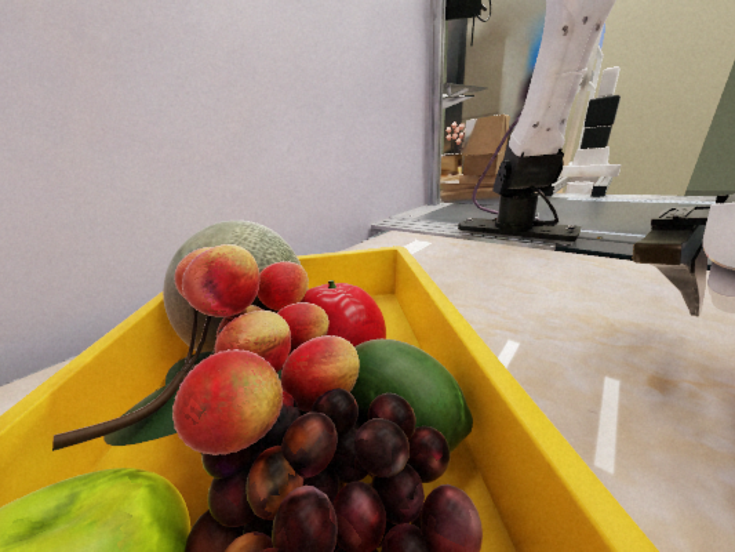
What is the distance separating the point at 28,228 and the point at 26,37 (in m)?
0.189

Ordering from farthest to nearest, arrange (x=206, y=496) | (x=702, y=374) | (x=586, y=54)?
(x=586, y=54)
(x=702, y=374)
(x=206, y=496)

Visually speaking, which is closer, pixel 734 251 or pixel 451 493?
pixel 451 493

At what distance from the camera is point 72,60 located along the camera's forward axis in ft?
0.934

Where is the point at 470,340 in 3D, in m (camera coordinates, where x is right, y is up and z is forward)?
(0.058, -0.036, 0.160)

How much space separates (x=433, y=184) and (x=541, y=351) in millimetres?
729

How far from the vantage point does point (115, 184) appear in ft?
1.085

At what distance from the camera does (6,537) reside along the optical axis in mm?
78

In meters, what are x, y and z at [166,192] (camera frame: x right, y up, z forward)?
(-0.282, 0.117, 0.373)

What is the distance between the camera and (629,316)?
284 mm

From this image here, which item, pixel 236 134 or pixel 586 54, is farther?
pixel 236 134

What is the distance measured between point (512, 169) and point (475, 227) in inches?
4.89

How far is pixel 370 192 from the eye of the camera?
704 mm

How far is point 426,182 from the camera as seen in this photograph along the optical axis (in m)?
0.907

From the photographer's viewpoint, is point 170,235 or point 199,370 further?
point 170,235

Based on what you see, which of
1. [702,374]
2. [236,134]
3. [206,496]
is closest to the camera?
[206,496]

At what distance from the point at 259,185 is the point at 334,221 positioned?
193 mm

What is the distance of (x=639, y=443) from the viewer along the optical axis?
0.168m

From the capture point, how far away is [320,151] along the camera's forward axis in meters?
0.560

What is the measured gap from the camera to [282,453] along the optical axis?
0.102m

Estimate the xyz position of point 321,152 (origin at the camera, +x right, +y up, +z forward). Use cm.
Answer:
(-9.5, 25.5, 56.3)

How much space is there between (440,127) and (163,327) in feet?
2.819

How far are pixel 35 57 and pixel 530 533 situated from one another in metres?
0.539
